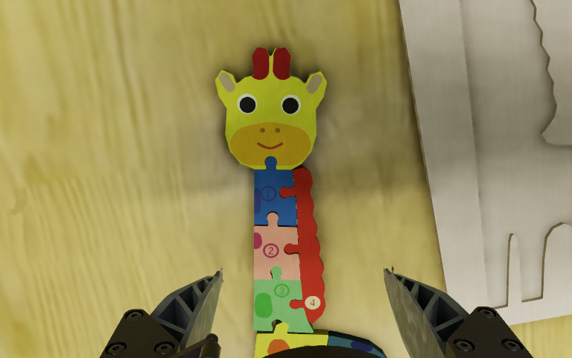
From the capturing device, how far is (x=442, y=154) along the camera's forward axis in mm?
278

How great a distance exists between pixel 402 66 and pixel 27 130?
22.7cm

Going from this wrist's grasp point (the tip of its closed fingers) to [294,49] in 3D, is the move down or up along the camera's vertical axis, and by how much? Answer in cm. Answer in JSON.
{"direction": "up", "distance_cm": 11.3}

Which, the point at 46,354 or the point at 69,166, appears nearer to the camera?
the point at 69,166

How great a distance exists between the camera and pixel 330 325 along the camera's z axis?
0.322 metres

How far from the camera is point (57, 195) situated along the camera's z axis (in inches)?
11.49

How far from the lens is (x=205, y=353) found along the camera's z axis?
0.120m

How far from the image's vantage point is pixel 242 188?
0.290 metres

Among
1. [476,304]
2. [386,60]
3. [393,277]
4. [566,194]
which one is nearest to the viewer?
[393,277]

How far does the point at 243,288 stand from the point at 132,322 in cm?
16.2

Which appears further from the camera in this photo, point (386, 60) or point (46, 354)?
point (46, 354)

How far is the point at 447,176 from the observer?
0.282 metres

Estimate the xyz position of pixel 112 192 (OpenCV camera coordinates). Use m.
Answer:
(-0.109, 0.008, 0.291)

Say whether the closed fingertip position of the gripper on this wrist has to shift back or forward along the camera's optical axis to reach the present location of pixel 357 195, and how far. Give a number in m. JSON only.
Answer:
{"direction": "forward", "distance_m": 0.070}

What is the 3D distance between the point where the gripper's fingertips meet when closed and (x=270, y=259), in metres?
0.080

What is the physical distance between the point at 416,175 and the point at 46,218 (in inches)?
9.32

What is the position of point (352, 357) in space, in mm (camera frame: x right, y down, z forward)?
(17, 44, 115)

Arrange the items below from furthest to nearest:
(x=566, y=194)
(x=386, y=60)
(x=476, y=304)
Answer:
1. (x=476, y=304)
2. (x=566, y=194)
3. (x=386, y=60)

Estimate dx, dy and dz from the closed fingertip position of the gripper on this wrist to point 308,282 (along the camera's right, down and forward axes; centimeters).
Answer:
(0.7, 2.9, 8.2)

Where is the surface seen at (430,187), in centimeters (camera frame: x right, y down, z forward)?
(8.9, 0.5, 28.4)

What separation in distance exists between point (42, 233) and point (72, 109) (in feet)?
0.282

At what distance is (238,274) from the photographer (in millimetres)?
309

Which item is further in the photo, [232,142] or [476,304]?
[476,304]

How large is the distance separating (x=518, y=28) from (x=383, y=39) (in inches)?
2.94

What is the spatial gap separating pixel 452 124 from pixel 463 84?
0.024 m

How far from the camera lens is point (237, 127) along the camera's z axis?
272 millimetres

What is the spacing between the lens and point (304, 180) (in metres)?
0.282
